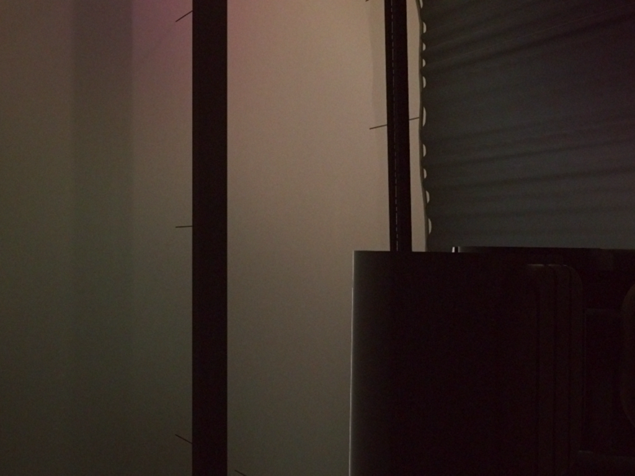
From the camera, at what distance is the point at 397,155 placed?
1.508m

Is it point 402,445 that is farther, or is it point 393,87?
point 393,87

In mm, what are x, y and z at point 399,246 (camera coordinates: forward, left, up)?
(1511, -200, -21)

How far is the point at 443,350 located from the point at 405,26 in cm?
158.9

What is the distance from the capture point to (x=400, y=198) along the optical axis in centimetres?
150.6

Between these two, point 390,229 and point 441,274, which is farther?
point 390,229

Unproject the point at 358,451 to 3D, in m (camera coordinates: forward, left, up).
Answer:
(0.046, -0.003, -0.016)

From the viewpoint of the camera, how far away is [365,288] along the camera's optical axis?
0.149ft

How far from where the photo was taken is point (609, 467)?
6.8 cm

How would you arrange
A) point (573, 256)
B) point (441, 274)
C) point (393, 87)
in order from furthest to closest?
point (393, 87) > point (573, 256) > point (441, 274)

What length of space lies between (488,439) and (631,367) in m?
0.023

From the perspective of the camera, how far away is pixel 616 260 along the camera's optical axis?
62 millimetres

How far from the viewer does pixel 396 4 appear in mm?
1505

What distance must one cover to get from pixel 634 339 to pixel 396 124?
148.7cm

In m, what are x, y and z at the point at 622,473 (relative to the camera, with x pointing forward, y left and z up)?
(0.067, -0.033, -0.026)

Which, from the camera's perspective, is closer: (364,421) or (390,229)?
(364,421)

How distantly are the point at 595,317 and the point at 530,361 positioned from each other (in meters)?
0.023

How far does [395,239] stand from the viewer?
1.532m

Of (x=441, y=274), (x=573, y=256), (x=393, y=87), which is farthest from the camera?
(x=393, y=87)

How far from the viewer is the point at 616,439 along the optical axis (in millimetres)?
61

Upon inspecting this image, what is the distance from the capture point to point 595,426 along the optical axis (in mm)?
63

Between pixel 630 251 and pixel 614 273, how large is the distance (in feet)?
0.035
